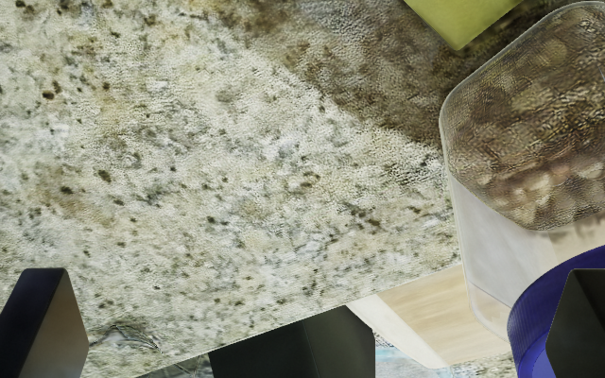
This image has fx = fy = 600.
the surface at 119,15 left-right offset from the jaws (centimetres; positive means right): -10.6
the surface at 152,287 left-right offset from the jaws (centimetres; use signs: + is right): -13.4
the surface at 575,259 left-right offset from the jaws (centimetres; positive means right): 10.3
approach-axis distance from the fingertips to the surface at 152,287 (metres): 0.289
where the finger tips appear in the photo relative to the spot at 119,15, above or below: below
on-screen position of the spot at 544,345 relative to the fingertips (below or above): below
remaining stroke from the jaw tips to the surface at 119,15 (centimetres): 24.2
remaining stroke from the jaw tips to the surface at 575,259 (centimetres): 8.5
